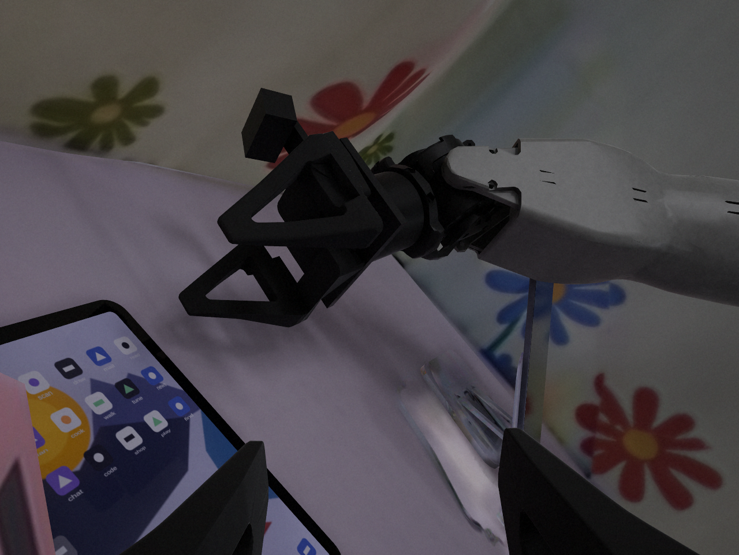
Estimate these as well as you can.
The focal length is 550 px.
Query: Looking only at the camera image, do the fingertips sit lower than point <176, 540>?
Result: no
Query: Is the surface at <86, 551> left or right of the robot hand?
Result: left
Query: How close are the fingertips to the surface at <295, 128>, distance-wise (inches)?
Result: 12 inches
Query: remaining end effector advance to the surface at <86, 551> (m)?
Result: 0.06 meters
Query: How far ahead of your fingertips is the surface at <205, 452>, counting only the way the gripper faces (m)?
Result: 0.14 meters
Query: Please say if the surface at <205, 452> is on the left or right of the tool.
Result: left
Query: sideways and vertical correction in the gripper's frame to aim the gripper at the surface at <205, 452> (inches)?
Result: 3 inches left, 5 inches down
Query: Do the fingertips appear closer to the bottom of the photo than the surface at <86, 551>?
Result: no
